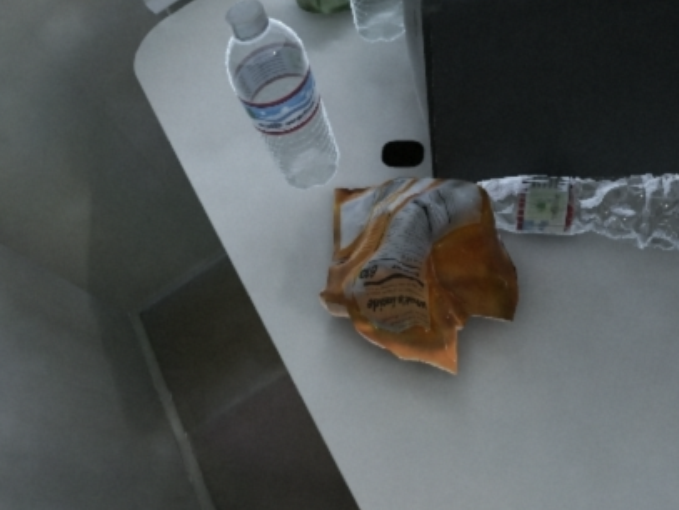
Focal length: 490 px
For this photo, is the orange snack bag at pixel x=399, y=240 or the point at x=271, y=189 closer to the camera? the orange snack bag at pixel x=399, y=240
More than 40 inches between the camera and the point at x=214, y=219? no
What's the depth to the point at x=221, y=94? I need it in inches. around 23 inches
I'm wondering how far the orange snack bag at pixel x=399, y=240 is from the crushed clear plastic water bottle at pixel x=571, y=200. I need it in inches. around 5 inches
